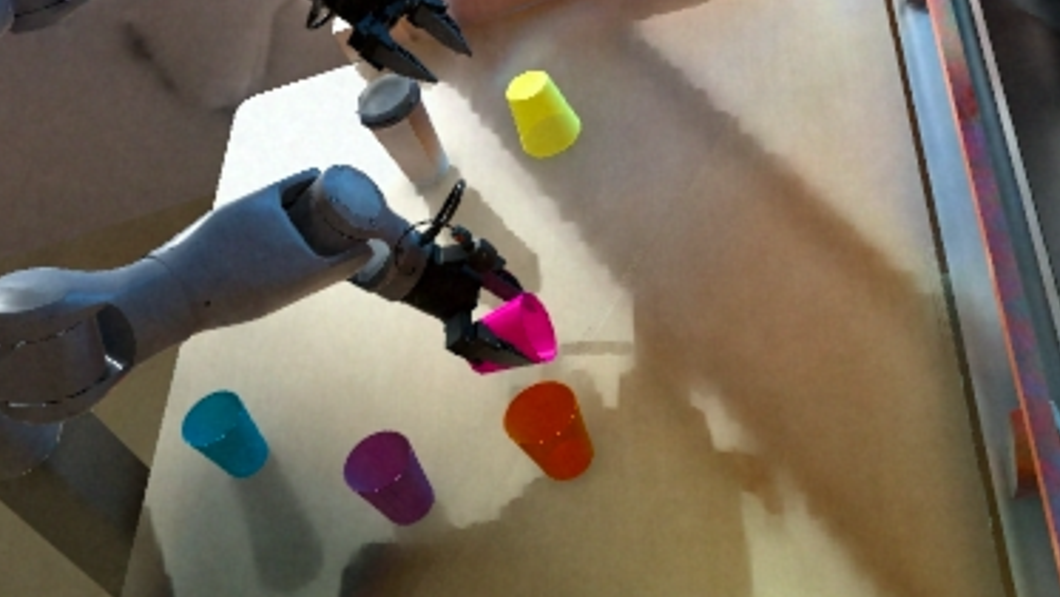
I want to know how far the pink plastic cup at <518, 325> is from the camera.
A) 5 ft
B) 2 ft
Answer: A
how far is it the orange plastic cup at <538, 416> to the blue plastic cup at <242, 450>
A) 2 ft
B) 1 ft
Answer: B
